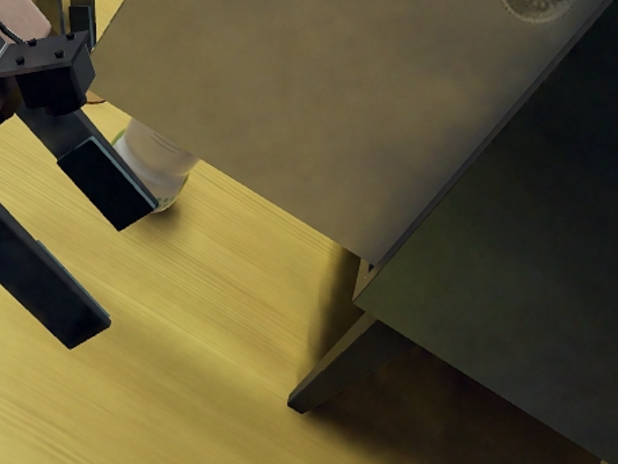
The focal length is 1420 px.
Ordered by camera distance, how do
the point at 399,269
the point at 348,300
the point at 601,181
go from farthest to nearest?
1. the point at 348,300
2. the point at 399,269
3. the point at 601,181

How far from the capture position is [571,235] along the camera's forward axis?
0.93m

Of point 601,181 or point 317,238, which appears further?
point 317,238

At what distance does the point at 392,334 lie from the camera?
40.33 inches

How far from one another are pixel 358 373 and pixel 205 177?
0.26m

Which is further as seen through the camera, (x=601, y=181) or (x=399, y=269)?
(x=399, y=269)

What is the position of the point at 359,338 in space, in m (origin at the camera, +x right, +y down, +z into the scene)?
(0.037, 0.077, 1.028)

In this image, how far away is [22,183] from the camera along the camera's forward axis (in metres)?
1.06

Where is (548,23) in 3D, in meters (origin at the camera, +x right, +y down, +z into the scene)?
(0.147, -0.128, 0.879)

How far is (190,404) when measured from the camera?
998 millimetres

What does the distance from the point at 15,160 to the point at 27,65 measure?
558mm

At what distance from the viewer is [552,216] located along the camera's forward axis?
3.026ft

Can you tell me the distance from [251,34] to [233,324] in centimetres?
26.8

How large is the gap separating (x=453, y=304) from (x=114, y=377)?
23.7 cm

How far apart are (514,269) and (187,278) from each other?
274 mm

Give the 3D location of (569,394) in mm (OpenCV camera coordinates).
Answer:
(181, 112, 996)

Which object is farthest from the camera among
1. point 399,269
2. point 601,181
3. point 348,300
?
point 348,300

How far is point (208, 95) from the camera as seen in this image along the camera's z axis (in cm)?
93.7

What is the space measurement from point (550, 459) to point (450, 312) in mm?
289

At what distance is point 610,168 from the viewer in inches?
35.34

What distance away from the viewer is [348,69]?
35.97 inches

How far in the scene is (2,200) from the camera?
103.7 cm

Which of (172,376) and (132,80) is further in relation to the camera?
(172,376)
